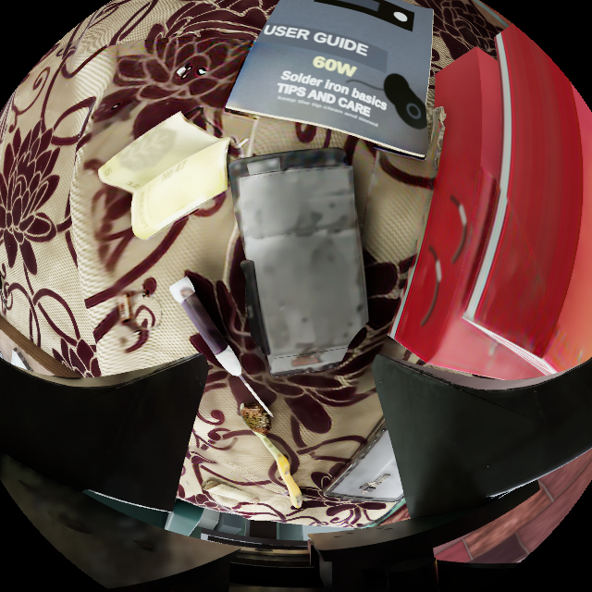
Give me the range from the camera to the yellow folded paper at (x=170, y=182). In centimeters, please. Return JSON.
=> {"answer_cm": 12.1}
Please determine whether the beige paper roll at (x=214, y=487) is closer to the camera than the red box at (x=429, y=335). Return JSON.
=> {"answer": false}
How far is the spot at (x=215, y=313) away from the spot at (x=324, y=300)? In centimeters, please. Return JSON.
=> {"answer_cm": 7.3}
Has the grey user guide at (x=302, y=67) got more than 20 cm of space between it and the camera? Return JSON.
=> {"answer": false}
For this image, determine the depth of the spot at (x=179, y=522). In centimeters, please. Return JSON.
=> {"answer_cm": 31.0}
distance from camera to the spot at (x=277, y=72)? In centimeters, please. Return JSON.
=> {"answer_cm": 10.8}
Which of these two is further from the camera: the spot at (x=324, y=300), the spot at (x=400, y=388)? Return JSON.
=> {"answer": "spot at (x=324, y=300)"}
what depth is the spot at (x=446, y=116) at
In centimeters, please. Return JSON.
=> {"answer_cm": 10.4}
